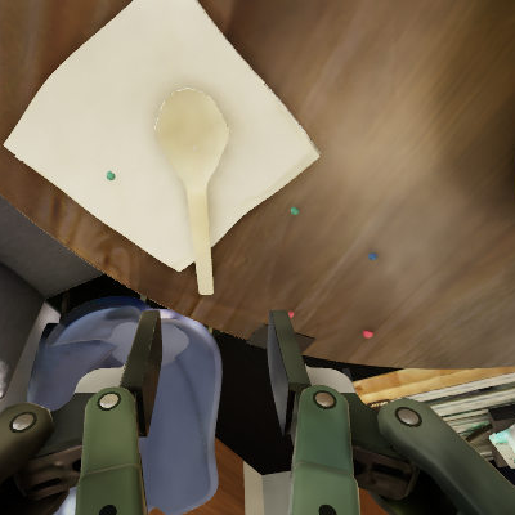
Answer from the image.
To center on point (116, 1), the arm must translate left.
To center on point (99, 13), the arm must translate left.
To center on point (504, 354), the arm must translate right.
Lining my fingers up with the cream spoon at (209, 135) takes a sideways move of 3 millimeters left.
